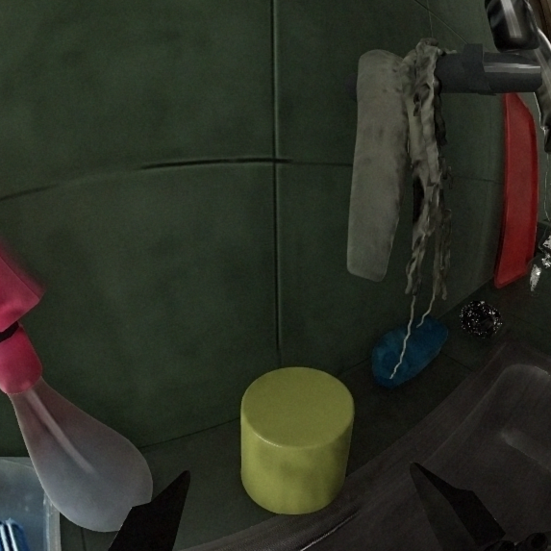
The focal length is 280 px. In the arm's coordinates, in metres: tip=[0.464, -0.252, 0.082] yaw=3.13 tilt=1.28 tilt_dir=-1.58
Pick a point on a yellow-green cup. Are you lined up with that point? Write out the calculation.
Yellow-green cup: pixel (291, 438)
Going straight down, the gripper lands at: (294, 512)
Offset right in the image: about -0.004 m
Offset up in the image: about 0.014 m
Image right, in the arm's axes = (cos(yaw), sin(yaw)) = (cos(3.13), sin(3.13)) = (-1.000, 0.012)
Image up, in the arm's axes = (-sin(yaw), cos(yaw)) = (-0.012, -1.000)
Move = offset right * image right + offset up * image up = -0.004 * (-1.000, 0.012) + 0.014 * (-0.012, -1.000) = (0.004, -0.014) m
Goal = tip + move = (0.464, -0.252) + (0.004, -0.014) = (0.468, -0.266) m
Length of the move = sqrt(0.004^2 + (-0.014)^2) = 0.015 m
Lined up (within 0.02 m)? 0.015 < 0.02, so yes
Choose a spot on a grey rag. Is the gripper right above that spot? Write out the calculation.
Grey rag: pixel (381, 111)
Going straight down, the gripper lands at: (294, 512)
Offset right in the image: about 0.051 m
Offset up in the image: about 0.094 m
Image right, in the arm's axes = (cos(yaw), sin(yaw)) = (cos(3.13), sin(3.13)) = (-1.000, 0.012)
Image up, in the arm's axes = (-sin(yaw), cos(yaw)) = (-0.012, -1.000)
Move = offset right * image right + offset up * image up = 0.051 * (-1.000, 0.012) + 0.094 * (-0.012, -1.000) = (-0.052, -0.093) m
Goal = tip + move = (0.464, -0.252) + (-0.052, -0.093) = (0.412, -0.345) m
Length of the move = sqrt((-0.052)^2 + (-0.093)^2) = 0.107 m
Lined up (within 0.02 m)? 0.107 >= 0.02, so no
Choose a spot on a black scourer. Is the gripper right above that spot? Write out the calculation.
Black scourer: pixel (472, 317)
Going straight down, the gripper lands at: (294, 512)
Offset right in the image: about 0.257 m
Offset up in the image: about 0.203 m
Image right, in the arm's axes = (cos(yaw), sin(yaw)) = (cos(3.13), sin(3.13)) = (-1.000, 0.012)
Image up, in the arm's axes = (-sin(yaw), cos(yaw)) = (-0.012, -1.000)
Move = offset right * image right + offset up * image up = 0.257 * (-1.000, 0.012) + 0.203 * (-0.012, -1.000) = (-0.259, -0.200) m
Goal = tip + move = (0.464, -0.252) + (-0.259, -0.200) = (0.205, -0.452) m
Length of the move = sqrt((-0.259)^2 + (-0.200)^2) = 0.327 m
Lined up (within 0.02 m)? 0.327 >= 0.02, so no
